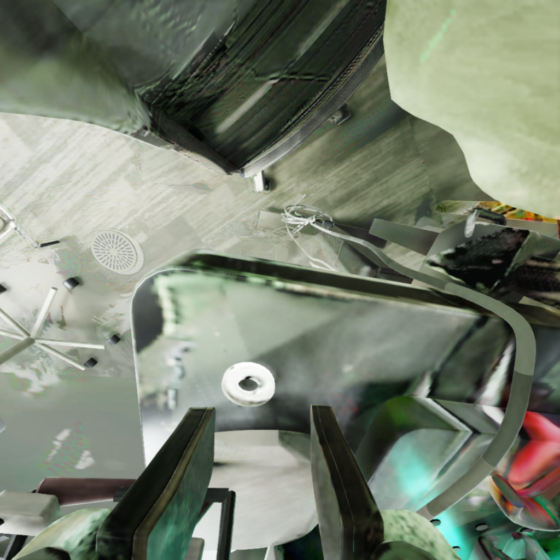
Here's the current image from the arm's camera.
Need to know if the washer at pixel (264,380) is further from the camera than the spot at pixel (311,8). no
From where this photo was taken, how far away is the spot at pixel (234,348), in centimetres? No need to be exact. The distance from the camera to the spot at pixel (234,348) is 8 centimetres.
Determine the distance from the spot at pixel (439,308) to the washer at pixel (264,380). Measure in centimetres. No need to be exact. As the crow flies, the spot at pixel (439,308) to the washer at pixel (264,380) is 7 centimetres.
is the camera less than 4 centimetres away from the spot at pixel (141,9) no
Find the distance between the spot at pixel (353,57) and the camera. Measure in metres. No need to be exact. The depth of the spot at pixel (353,57) is 0.38 metres.
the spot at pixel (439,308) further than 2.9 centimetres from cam yes
